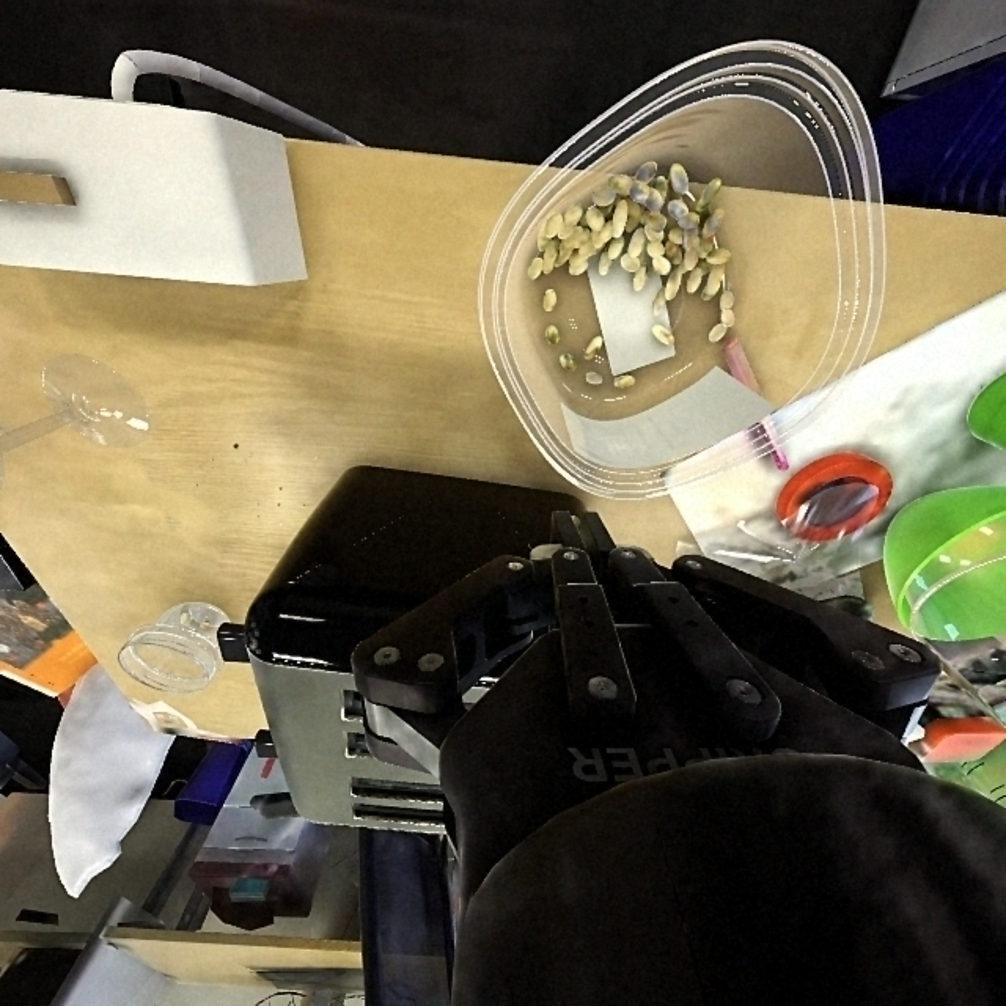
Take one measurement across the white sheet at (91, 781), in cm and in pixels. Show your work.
Physical size ≈ 18.5 cm
Edges: (50, 764), (144, 805)
Size in the image = sqrt((144 - 50)^2 + (805 - 764)^2) = 103 px
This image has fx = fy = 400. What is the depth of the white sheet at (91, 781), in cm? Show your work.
Distance from the camera = focal length * physical size / size in the image = 400 * 18.5 / 103 = 71.8 cm
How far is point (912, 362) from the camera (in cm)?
30.9
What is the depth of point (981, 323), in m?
0.294
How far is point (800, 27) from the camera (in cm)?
71.4
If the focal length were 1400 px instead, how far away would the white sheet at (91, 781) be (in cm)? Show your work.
Distance from the camera = focal length * physical size / size in the image = 1400 * 18.5 / 103 = 251.5 cm
